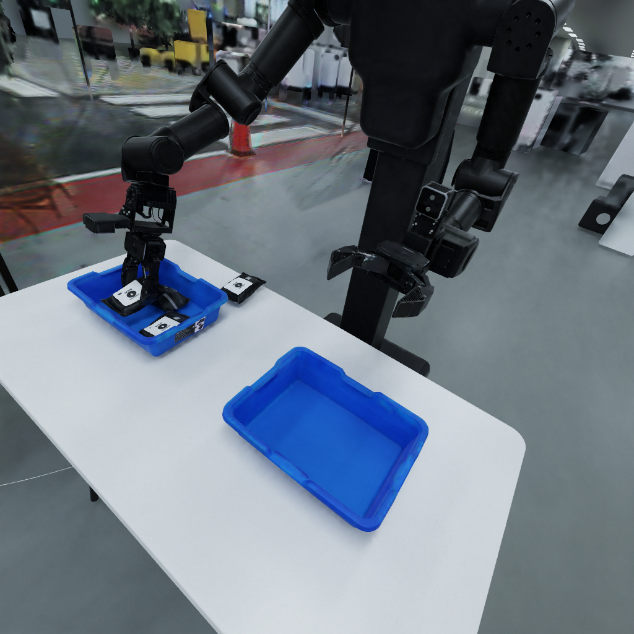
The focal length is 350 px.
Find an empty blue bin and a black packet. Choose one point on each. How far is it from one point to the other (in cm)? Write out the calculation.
Empty blue bin: pixel (351, 460), depth ≈ 66.2 cm
Black packet: pixel (130, 294), depth ≈ 85.0 cm
Offset in the image plane ≈ 60.6 cm
Depth offset = 85.0 - 66.2 = 18.8 cm
Total distance = √(offset in the image plane² + depth offset²) = √(60.6² + 18.8²) = 63.4 cm
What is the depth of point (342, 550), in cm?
54.7
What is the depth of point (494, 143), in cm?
75.8
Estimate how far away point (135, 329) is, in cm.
85.8
